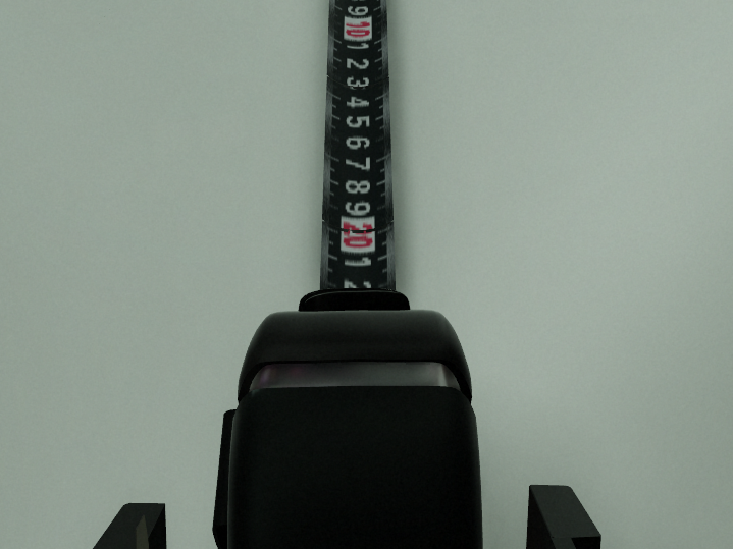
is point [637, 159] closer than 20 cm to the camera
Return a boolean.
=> false
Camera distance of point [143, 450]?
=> 23.7 cm
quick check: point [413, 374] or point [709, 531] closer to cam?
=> point [413, 374]
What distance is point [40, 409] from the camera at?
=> 24.5 cm
